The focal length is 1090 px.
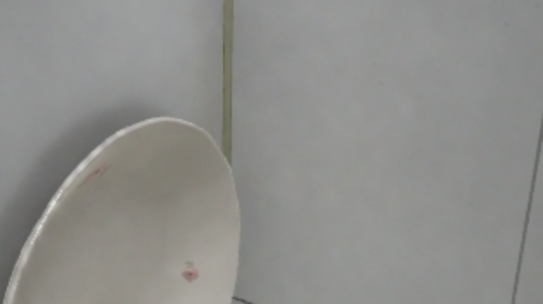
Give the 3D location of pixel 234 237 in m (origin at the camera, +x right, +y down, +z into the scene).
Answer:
(-0.020, 0.045, 0.572)

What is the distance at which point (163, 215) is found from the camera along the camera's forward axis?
548 mm

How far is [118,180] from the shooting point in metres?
0.508

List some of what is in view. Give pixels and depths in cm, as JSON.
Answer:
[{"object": "white plate", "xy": [87, 285], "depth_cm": 51.2}]

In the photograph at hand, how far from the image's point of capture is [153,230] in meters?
0.548

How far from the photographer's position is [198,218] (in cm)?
55.8

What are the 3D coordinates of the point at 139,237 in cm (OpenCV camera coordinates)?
(-6.6, 4.3, 54.2)

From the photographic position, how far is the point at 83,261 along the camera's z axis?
1.658 ft

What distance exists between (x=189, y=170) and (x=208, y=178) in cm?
1.4

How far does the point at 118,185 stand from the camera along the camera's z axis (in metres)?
0.511

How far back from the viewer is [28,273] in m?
0.468

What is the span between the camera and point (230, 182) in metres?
0.553
